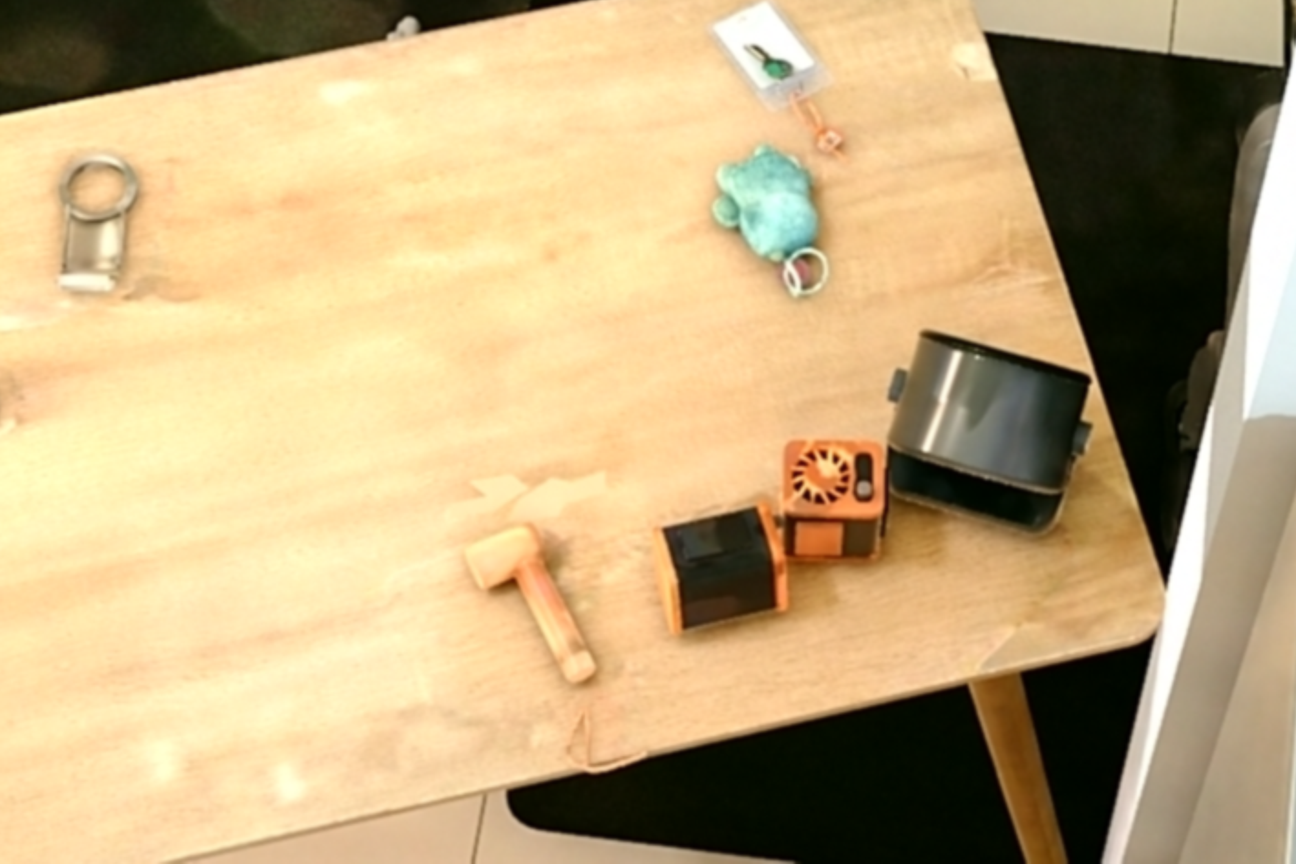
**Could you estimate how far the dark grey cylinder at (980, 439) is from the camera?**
9.9 feet.

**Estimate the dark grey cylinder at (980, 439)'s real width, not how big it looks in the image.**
0.5 feet.

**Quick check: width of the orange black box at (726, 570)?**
0.4 feet.

